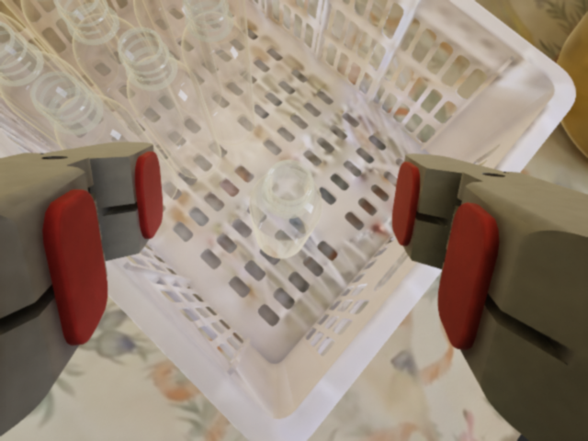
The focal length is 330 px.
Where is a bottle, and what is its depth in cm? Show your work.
Location: (174, 108)
Endpoints: (142, 122), (197, 81)
Apparent size = sqrt((197 - 142)^2 + (122 - 81)^2) = 69 px
Physical size: about 5.1 cm
Distance = focal length * physical size / apparent size = 330 * 5.1 / 69 = 24.4 cm
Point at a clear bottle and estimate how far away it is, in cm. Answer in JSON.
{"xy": [279, 210], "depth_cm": 20.5}
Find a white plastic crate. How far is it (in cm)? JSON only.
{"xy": [257, 401], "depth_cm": 18.1}
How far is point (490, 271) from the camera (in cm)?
6.2
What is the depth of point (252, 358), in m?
0.27
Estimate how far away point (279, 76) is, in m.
0.40
